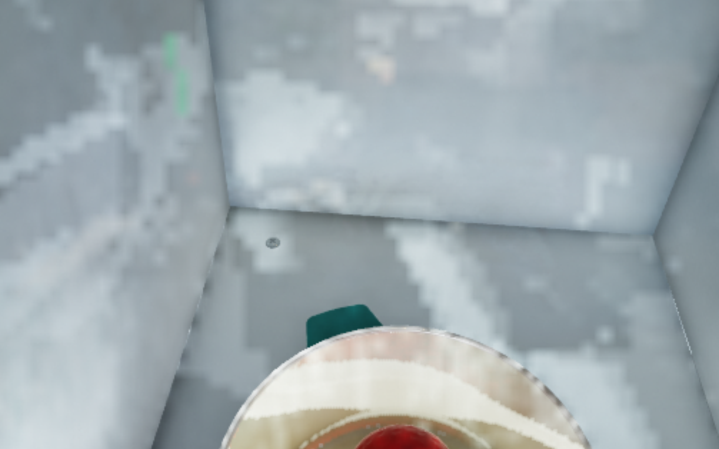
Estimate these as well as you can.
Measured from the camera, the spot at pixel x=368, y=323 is 28 cm away.
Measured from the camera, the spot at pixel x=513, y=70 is 33 cm away.
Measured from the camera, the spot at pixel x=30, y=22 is 17 cm away.
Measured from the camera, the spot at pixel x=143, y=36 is 25 cm away.
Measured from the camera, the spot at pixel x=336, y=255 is 38 cm away.
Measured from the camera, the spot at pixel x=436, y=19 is 31 cm away.
